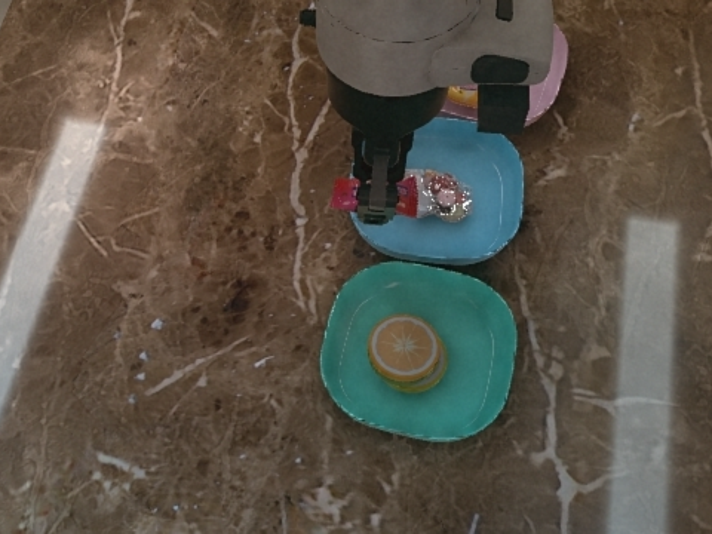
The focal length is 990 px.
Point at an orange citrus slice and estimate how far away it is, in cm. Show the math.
Position in the image: (396, 353)
Edges: (368, 347), (440, 347)
Apparent size = 440 - 368 = 72 px
Actual size: about 5.0 cm
Distance from the camera = focal length * actual size / apparent size = 990 * 5.0 / 72 = 68.8 cm
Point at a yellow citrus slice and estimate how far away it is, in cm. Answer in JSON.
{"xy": [441, 361], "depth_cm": 70.4}
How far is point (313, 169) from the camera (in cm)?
81.1
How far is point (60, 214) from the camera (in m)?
0.80
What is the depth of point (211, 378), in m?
0.72
